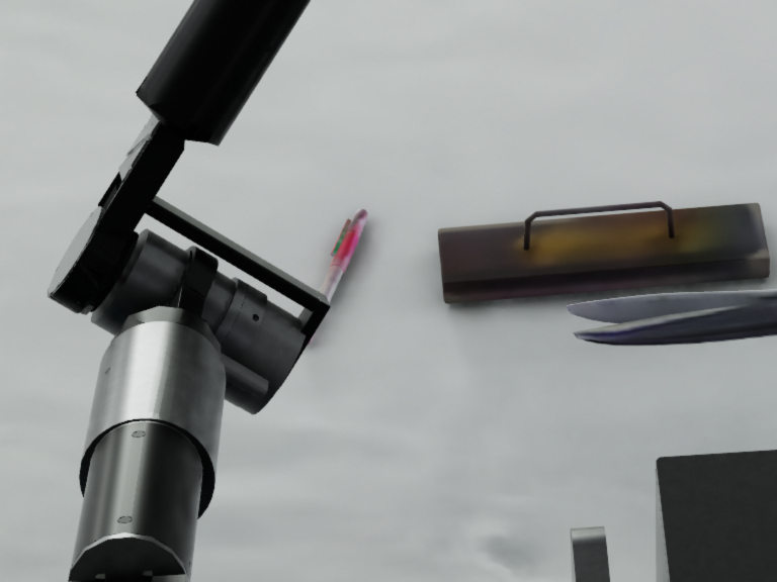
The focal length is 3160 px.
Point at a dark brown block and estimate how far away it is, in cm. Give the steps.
Pixel: (640, 248)
Edges: (440, 261), (765, 235)
Apparent size = sqrt((765 - 440)**2 + (261 - 235)**2) = 326 px
Physical size ~ 22.9 cm
Distance from the camera = focal length * physical size / apparent size = 3160 * 22.9 / 326 = 222.0 cm
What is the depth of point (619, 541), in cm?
204.7
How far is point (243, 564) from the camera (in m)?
2.042
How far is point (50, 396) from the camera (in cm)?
215.5
